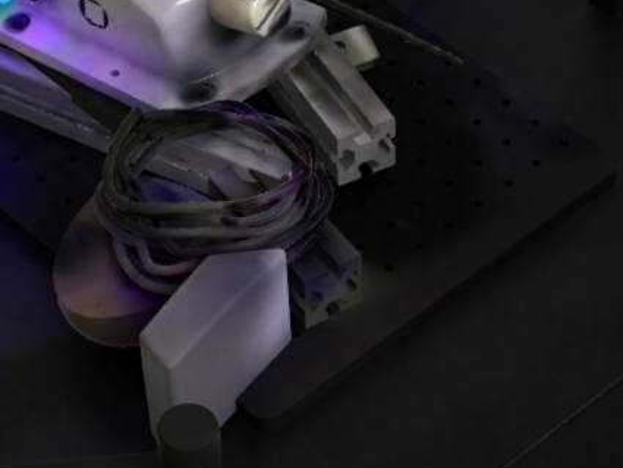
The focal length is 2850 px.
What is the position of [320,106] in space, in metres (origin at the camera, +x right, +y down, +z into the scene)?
(0.005, -0.078, 1.733)

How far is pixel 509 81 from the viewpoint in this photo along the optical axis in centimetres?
182.9

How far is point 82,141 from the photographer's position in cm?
176.9

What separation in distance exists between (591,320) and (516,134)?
0.15m

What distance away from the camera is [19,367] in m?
1.67

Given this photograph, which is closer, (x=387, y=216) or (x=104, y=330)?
(x=104, y=330)

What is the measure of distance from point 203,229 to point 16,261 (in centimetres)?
16.2

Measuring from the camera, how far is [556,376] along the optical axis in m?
1.66

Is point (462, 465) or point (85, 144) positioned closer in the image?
point (462, 465)

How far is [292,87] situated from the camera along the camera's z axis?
5.751ft

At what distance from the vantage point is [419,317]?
5.507ft

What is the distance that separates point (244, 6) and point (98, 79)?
0.364ft

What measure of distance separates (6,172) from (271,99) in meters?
0.17

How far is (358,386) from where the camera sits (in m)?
1.65

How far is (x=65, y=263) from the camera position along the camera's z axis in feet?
5.39

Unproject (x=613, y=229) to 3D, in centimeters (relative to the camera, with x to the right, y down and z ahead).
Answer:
(18.4, -0.3, 173.7)

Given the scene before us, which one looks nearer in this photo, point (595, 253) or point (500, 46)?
point (595, 253)
